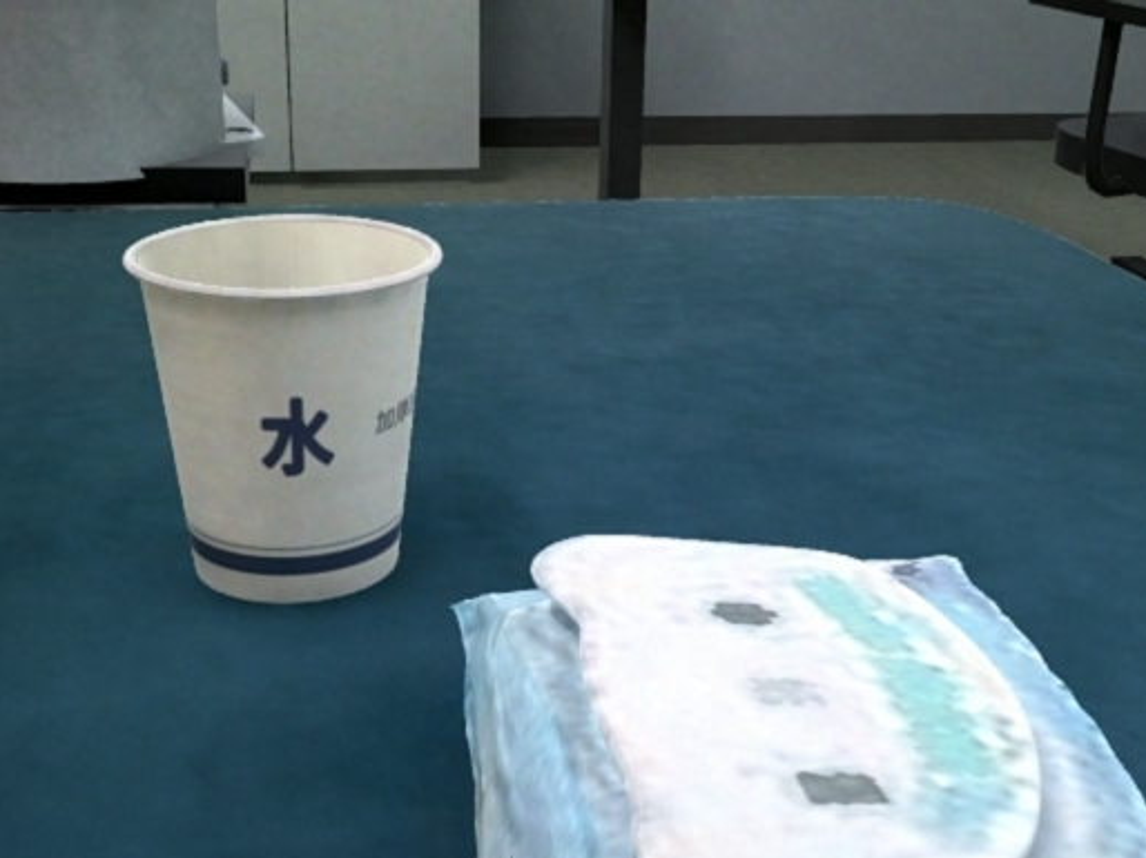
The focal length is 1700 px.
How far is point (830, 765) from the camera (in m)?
0.263
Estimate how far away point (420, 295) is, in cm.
41.7
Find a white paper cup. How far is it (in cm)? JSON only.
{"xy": [255, 324], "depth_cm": 39.0}
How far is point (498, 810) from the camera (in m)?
0.309
